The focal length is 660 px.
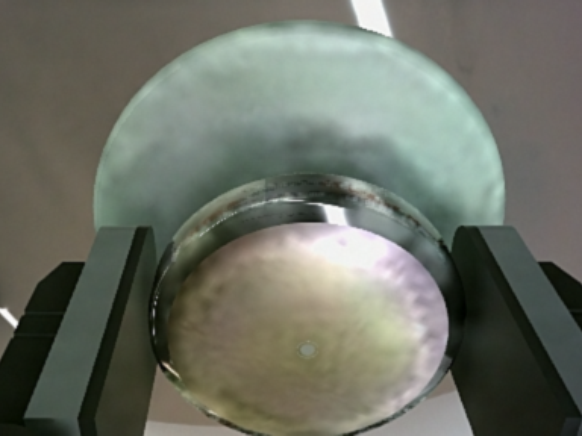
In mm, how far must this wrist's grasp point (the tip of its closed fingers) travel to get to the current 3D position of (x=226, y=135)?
28

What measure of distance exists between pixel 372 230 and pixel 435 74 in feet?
0.105

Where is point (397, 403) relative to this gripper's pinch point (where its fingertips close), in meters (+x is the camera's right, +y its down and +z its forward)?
(0.013, 0.015, 0.001)

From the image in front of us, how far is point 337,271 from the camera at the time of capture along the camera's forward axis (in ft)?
0.272

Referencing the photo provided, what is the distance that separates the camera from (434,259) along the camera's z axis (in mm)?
84

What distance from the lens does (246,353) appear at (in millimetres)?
89

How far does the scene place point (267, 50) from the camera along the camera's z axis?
97 mm

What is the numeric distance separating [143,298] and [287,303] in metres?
0.019

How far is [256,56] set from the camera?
9.7 cm

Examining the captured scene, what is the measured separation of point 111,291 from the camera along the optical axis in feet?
0.252

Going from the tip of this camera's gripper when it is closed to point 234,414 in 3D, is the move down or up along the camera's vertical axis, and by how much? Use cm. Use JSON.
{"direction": "down", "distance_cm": 1.7}

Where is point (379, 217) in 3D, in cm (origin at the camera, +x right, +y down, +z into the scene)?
(1.1, 0.0, 8.1)

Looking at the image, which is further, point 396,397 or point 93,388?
point 396,397

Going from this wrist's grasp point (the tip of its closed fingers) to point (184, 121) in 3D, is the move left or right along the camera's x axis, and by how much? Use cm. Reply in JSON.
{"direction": "left", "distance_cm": 1.8}

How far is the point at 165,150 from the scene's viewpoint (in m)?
0.103

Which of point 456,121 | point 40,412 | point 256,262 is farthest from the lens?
point 456,121

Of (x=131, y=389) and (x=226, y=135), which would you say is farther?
(x=226, y=135)

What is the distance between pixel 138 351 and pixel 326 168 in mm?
40

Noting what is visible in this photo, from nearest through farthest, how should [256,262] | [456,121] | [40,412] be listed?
1. [40,412]
2. [256,262]
3. [456,121]

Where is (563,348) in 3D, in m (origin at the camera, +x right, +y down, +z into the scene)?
(0.028, 0.014, 0.071)

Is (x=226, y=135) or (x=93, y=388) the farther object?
(x=226, y=135)

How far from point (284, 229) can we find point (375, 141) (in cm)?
3.0

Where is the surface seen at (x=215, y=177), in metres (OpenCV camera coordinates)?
(-0.012, -0.006, 0.105)

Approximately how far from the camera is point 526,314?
0.249 feet

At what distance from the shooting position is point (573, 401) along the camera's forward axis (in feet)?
0.212

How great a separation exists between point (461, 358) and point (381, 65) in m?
0.043
